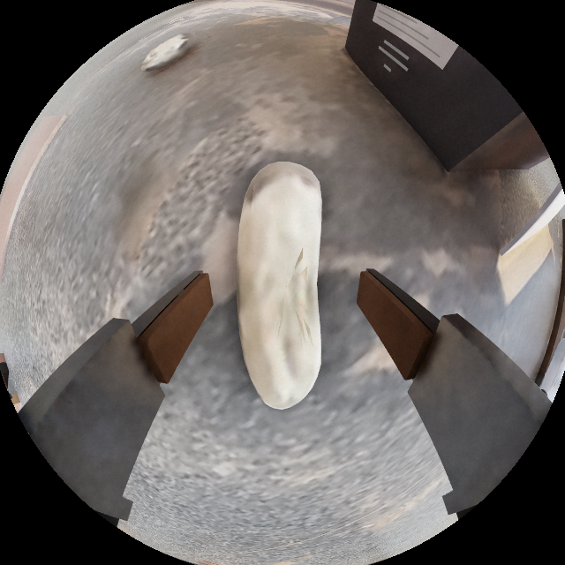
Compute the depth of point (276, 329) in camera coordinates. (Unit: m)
0.076 m
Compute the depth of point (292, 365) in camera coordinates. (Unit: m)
0.075 m
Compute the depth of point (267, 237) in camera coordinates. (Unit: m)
0.077 m
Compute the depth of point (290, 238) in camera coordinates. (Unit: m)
0.076 m
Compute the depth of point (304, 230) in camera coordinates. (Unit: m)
0.077 m
